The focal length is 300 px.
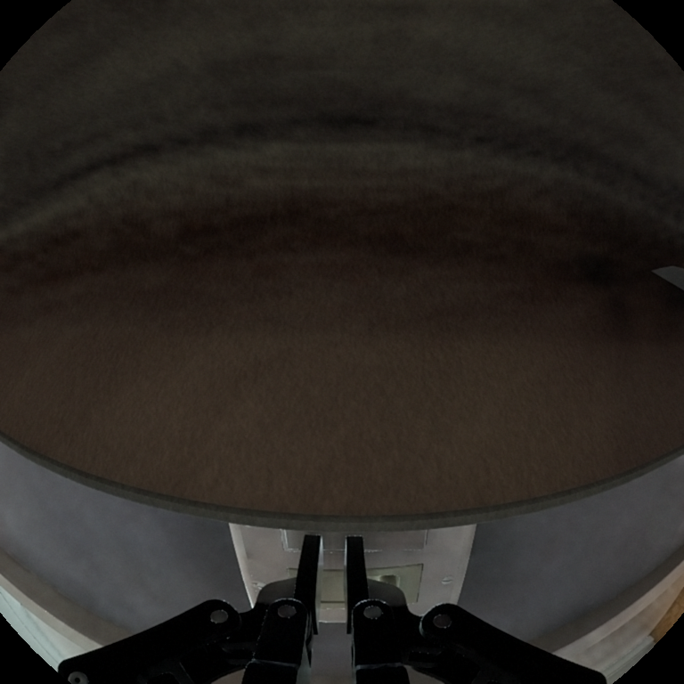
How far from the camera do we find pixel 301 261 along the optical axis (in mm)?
112

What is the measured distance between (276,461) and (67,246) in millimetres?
164

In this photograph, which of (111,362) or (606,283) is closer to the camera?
(111,362)

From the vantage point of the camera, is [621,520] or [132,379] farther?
[621,520]

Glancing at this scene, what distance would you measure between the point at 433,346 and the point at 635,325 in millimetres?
127

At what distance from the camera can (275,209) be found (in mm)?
113

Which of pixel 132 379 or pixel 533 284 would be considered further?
pixel 533 284

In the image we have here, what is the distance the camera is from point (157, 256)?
11.2cm

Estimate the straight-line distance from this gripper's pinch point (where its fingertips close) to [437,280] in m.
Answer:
0.12

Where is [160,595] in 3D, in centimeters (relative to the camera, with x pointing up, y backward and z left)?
(-17.2, -12.5, 12.3)

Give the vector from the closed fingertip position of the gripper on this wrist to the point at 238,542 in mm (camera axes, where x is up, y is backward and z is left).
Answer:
(-9, -12, 47)

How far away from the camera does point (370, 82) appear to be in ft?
0.23

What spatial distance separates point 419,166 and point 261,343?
0.09m

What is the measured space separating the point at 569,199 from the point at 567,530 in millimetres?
189

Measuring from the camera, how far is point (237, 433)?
76 mm

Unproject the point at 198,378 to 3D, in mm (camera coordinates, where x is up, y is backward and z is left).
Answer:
(-11, -88, 46)

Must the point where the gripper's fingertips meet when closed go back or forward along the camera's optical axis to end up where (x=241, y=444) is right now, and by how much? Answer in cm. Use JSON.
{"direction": "back", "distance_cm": 3.0}

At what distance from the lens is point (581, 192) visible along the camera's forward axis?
0.343ft

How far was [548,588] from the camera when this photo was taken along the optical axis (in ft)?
0.41

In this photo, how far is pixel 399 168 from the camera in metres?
0.11

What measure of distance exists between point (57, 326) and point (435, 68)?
188 mm

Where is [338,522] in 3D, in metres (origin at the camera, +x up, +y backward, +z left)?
(-0.041, -0.060, 0.001)

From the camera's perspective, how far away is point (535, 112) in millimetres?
71

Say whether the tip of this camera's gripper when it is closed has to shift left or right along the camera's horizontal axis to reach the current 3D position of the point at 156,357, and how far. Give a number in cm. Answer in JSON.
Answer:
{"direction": "left", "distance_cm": 6.2}

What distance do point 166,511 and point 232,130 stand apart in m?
0.18
